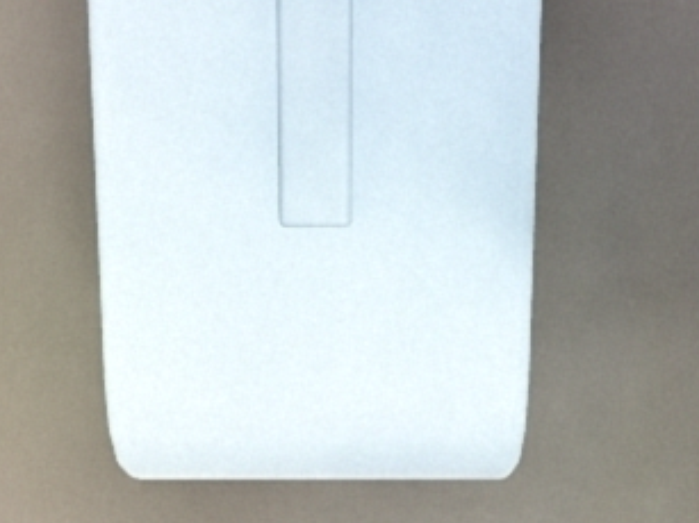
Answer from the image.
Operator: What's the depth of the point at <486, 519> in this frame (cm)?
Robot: 23.2 cm
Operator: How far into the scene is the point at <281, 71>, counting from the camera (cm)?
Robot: 14.2 cm
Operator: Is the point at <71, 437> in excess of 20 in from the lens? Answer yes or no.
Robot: no
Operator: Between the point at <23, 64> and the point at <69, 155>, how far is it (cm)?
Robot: 2.0 cm
